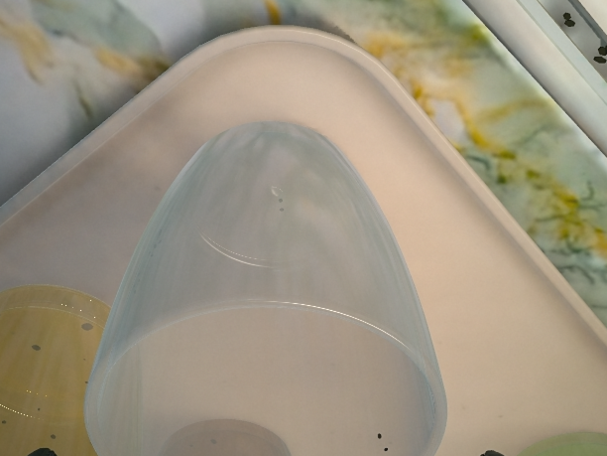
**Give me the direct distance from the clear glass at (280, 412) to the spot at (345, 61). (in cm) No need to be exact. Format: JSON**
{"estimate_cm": 9}

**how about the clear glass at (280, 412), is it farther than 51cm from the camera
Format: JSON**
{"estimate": false}

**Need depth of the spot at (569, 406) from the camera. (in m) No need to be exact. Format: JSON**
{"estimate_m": 0.29}

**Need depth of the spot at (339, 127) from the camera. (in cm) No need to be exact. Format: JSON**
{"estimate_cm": 22}

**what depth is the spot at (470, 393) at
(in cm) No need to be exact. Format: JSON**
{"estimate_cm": 28}

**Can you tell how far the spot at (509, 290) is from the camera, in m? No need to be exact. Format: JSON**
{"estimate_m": 0.25}

